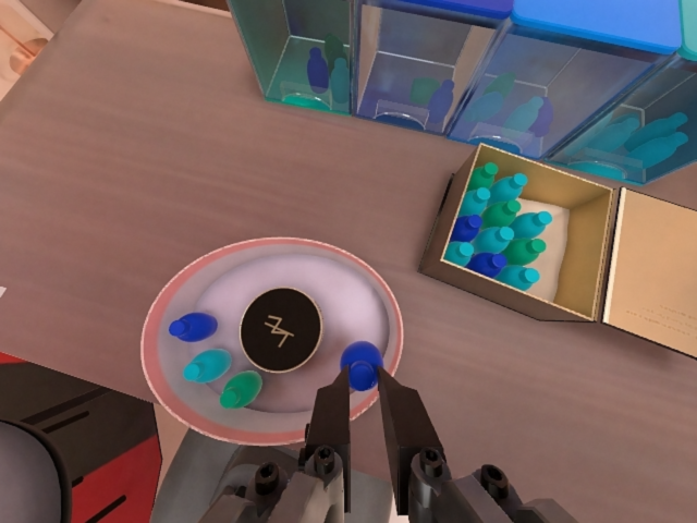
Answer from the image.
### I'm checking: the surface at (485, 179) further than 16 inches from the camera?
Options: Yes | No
No

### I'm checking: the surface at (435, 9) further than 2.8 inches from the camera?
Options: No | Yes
Yes

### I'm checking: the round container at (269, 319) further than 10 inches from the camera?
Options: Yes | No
No

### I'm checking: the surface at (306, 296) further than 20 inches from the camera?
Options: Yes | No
No

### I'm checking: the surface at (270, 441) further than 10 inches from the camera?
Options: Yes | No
No

